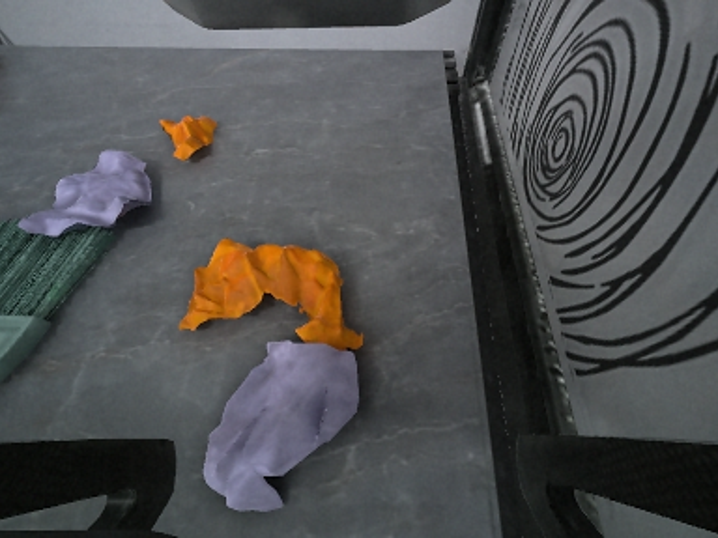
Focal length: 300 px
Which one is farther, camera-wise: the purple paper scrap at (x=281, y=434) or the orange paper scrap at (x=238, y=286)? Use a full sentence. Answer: In this photo, of the purple paper scrap at (x=281, y=434) and the orange paper scrap at (x=238, y=286), the more distant one is the orange paper scrap.
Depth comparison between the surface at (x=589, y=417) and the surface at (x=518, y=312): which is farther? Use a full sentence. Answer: Measured from the camera, the farther of the surface at (x=589, y=417) and the surface at (x=518, y=312) is the surface at (x=518, y=312).
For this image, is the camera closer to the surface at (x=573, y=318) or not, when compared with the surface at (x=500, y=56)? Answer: Yep
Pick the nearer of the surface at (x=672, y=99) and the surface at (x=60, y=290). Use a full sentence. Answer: Between the surface at (x=60, y=290) and the surface at (x=672, y=99), the nearer to the camera turns out to be the surface at (x=672, y=99).
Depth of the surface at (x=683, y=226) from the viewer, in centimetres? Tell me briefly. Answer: The surface at (x=683, y=226) is at a depth of 10.8 centimetres.
